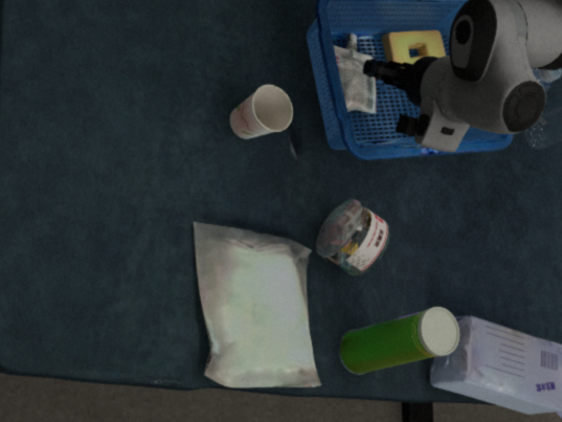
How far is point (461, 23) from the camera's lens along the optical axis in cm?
193.1

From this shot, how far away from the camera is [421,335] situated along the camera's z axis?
204.3cm

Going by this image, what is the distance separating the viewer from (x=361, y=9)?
2.29 m

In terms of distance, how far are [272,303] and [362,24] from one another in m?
0.51

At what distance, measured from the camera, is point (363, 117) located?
7.641 ft

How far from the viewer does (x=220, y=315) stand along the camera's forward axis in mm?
2073

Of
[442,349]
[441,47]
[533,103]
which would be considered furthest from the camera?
[441,47]

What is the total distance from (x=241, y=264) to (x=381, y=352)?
23.8 cm

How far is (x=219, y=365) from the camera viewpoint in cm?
205.3

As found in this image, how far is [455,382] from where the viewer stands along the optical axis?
7.331 ft

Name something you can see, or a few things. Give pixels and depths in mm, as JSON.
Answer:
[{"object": "green can", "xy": [361, 353], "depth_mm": 2160}, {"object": "clear plastic bottle", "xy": [555, 133], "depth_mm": 2457}, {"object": "white paper cup", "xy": [271, 102], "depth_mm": 2183}, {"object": "white plastic bag", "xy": [266, 273], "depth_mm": 2121}]

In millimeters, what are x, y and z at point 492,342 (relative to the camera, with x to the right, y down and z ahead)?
(324, 202, 2266)

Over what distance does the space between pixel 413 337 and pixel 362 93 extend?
0.44 m

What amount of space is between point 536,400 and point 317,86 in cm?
59.0

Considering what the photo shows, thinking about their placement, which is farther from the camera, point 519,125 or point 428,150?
point 428,150

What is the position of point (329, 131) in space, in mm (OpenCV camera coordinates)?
(74, -122, 2257)

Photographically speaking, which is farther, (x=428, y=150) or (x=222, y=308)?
(x=428, y=150)

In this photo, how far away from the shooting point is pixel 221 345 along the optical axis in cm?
206.3
